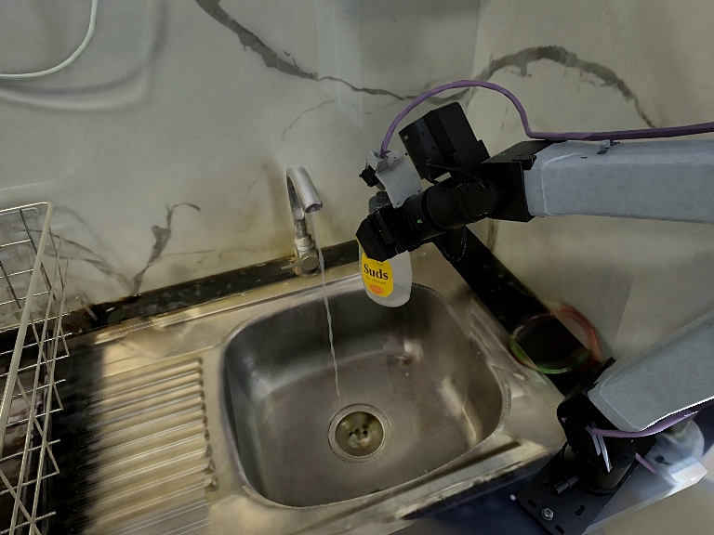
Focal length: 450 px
What's the camera's distance to the silver faucet spout located at 302,186? No need to be exact.

63 centimeters or so.

Depth reading at the white hose located at 47,71? No need to be exact.

56 centimeters, roughly.

How far away from the viewer does the dish rack located at 31,501 sit? No need to be exact.

Somewhere near 54 centimeters.

How much more depth does pixel 452,151 have than pixel 677,193? No need to be exact.

That's about 14 centimeters.

distance the silver faucet spout located at 302,186 and the white hose located at 47,71
No need to be exact.

About 34 centimeters apart.

